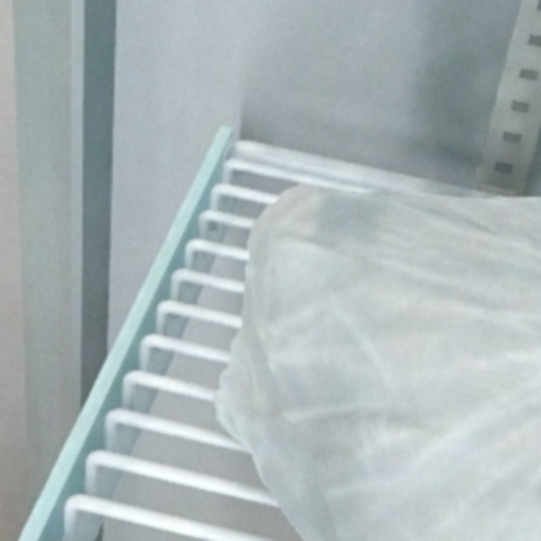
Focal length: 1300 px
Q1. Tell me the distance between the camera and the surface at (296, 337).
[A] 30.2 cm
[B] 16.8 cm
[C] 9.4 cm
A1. [A]

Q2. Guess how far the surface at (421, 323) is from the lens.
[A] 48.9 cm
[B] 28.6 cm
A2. [B]

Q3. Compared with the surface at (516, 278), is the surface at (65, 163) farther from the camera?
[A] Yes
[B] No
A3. [A]

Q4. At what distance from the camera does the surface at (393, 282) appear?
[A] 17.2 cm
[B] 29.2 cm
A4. [B]

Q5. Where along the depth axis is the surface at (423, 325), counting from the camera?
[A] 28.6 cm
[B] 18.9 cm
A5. [A]

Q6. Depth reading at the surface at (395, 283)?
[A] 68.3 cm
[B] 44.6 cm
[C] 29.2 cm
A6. [C]

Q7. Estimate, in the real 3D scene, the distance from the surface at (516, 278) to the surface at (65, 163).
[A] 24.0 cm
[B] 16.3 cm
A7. [A]

